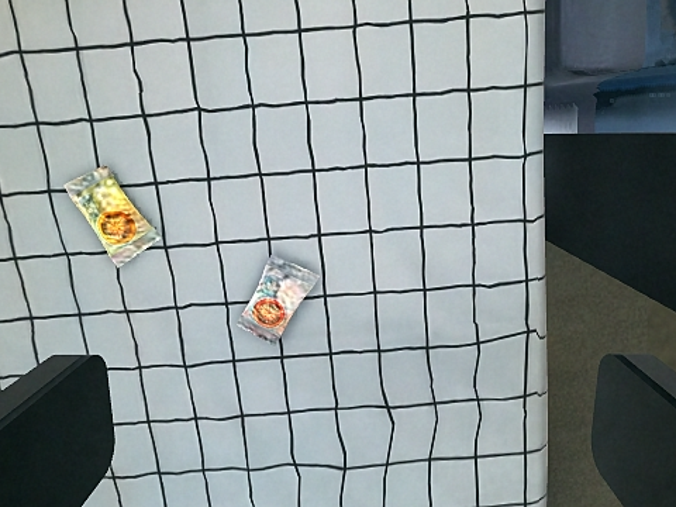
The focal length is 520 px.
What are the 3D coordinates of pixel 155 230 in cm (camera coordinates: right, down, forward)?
(-13.3, -1.7, 38.5)

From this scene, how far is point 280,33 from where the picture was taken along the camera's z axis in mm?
355

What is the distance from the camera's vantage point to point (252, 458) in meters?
0.428

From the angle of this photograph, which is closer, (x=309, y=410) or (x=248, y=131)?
(x=248, y=131)

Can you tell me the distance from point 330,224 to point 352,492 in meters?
0.227

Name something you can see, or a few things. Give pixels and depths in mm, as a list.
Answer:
- yellow wrapped candy (97,196): 373 mm

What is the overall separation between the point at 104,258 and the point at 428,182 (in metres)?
0.245

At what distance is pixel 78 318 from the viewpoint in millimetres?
407

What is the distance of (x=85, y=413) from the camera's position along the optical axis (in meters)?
0.085

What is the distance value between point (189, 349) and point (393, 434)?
176 millimetres

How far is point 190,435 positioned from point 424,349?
202 millimetres

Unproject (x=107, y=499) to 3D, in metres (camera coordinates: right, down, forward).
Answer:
(-0.192, 0.206, 0.443)

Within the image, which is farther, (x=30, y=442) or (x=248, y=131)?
(x=248, y=131)

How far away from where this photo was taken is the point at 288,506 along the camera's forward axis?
43.8 centimetres

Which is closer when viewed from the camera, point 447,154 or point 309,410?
point 447,154

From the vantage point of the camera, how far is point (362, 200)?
379 mm

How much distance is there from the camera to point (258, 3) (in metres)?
0.351

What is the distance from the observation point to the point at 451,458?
42.4 centimetres
